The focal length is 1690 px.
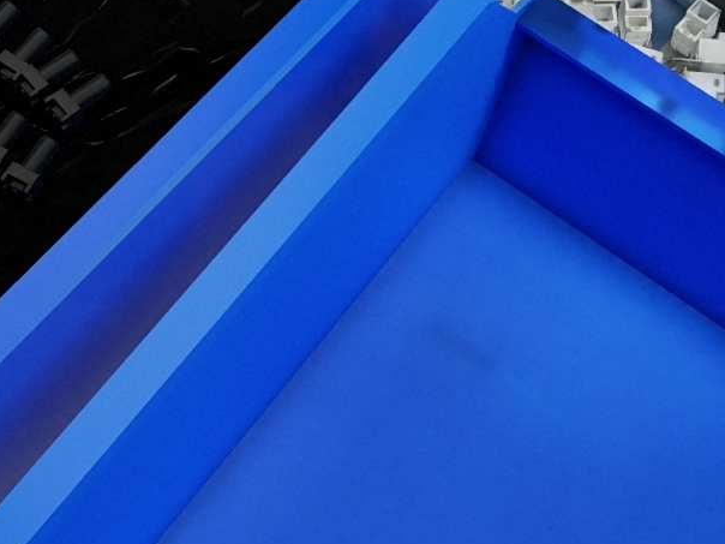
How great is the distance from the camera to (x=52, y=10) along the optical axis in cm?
57.3

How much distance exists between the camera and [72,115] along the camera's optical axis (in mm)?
544

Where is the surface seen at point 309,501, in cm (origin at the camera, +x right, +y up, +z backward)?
(-1.9, -8.0, -59.5)

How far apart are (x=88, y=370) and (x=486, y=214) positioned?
194mm

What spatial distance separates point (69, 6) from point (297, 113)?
11.4 centimetres

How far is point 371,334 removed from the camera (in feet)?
2.032

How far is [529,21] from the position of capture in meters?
0.576

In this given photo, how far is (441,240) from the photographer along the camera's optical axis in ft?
2.082

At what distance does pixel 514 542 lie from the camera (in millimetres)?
591

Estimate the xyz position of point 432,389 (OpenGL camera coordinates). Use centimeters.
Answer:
(2.5, -4.2, -61.2)

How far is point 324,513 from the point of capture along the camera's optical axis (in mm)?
593

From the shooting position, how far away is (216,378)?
525mm

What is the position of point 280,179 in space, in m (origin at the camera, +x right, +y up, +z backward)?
(-0.026, 0.029, -0.536)

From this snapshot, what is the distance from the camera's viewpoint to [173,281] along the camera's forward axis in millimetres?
515
